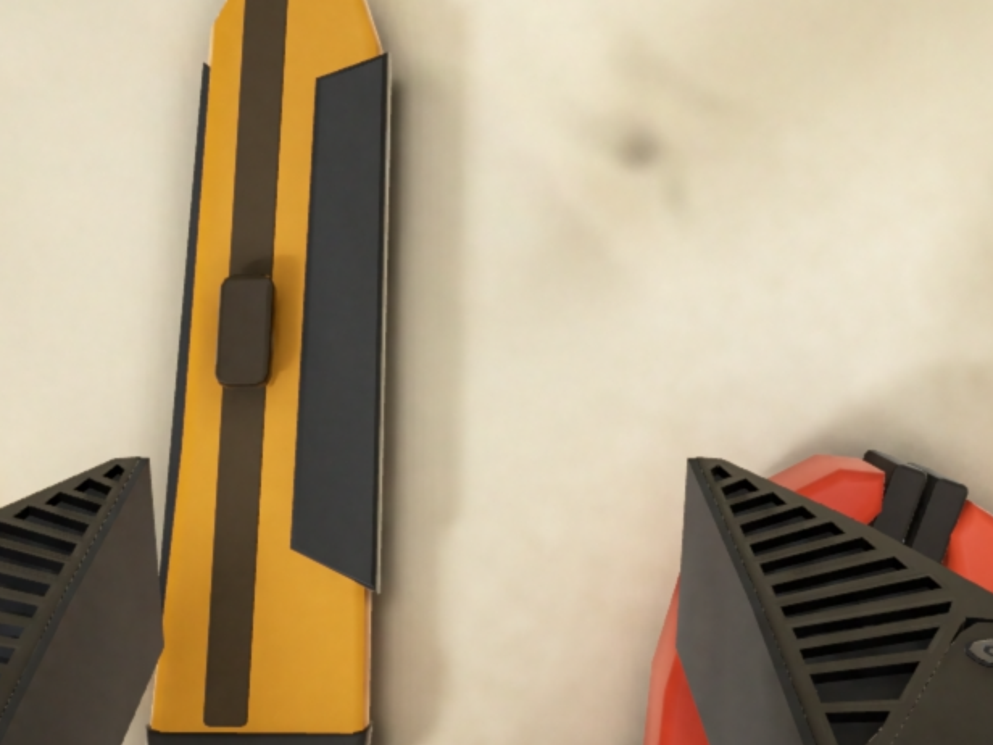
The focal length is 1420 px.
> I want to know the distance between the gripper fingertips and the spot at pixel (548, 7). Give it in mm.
Looks like 100 mm.
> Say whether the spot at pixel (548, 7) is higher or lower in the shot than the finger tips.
The spot at pixel (548, 7) is higher in the shot.
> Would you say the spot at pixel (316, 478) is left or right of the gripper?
Confirmed: left.
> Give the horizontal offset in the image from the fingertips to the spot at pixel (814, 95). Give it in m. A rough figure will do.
Should be 0.06 m to the right.
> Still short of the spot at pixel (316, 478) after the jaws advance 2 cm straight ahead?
yes
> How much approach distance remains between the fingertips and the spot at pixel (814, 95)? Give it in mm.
Around 66 mm forward.
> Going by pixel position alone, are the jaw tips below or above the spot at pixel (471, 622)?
In the shot, the jaw tips are above the spot at pixel (471, 622).
